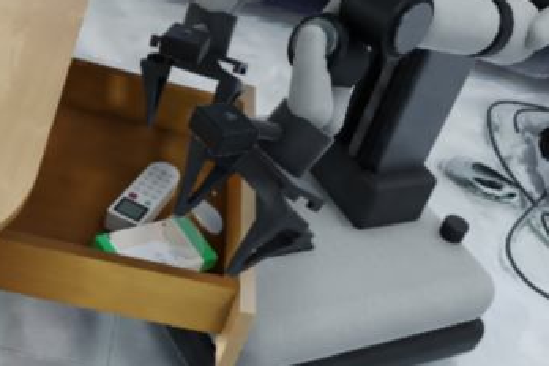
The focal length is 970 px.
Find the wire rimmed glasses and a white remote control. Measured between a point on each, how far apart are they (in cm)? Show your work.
Wire rimmed glasses: pixel (183, 243), depth ~ 102.6 cm
White remote control: pixel (147, 202), depth ~ 107.2 cm
Difference across the image ~ 6.2 cm
Depth difference = 107.2 - 102.6 = 4.6 cm
Total distance = sqrt(difference across the image**2 + depth difference**2) = sqrt(6.2**2 + 4.6**2) = 7.7 cm
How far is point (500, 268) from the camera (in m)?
1.819
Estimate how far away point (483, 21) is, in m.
0.892
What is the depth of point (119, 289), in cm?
95.1
